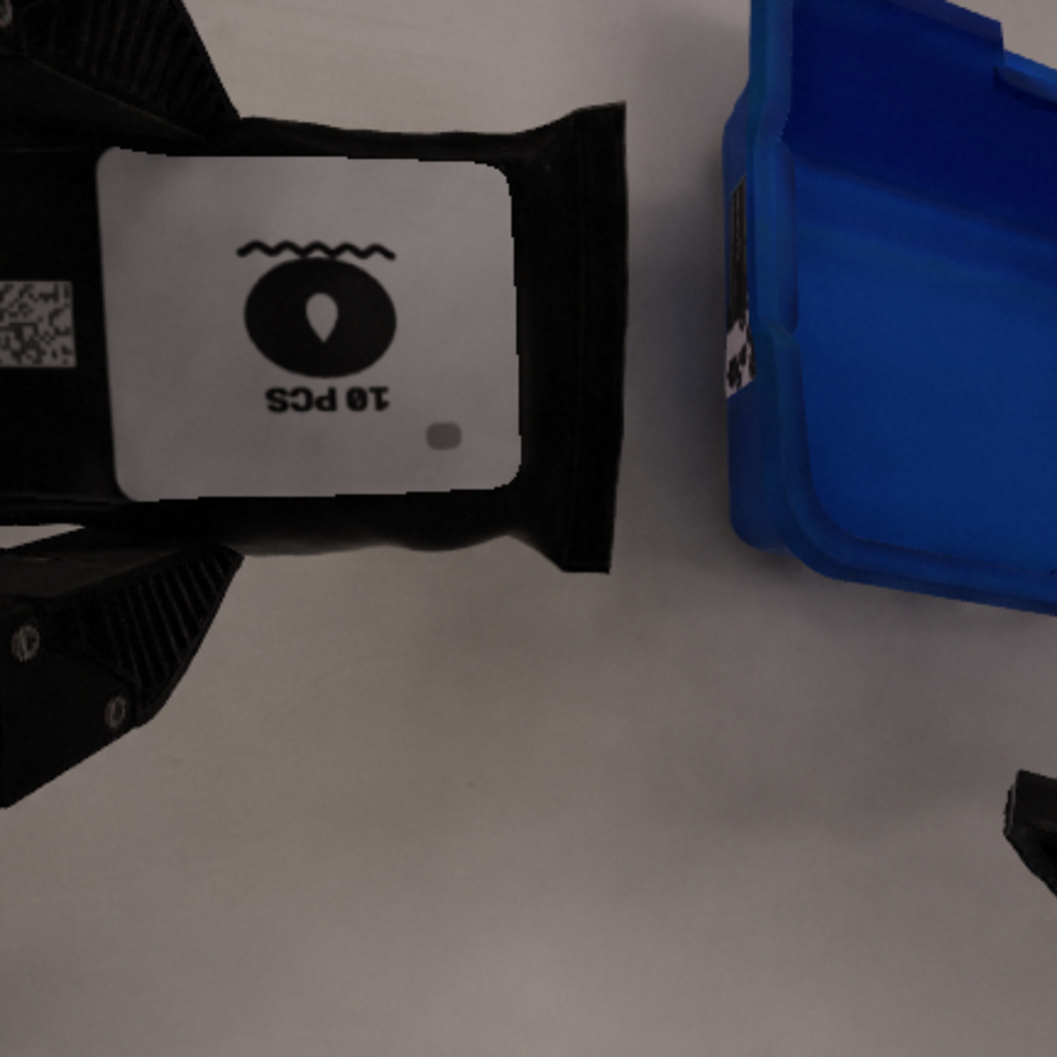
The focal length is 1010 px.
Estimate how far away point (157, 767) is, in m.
0.291
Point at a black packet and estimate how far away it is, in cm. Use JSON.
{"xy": [236, 336], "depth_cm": 15.7}
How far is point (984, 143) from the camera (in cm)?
45.0
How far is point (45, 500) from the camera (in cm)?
15.2
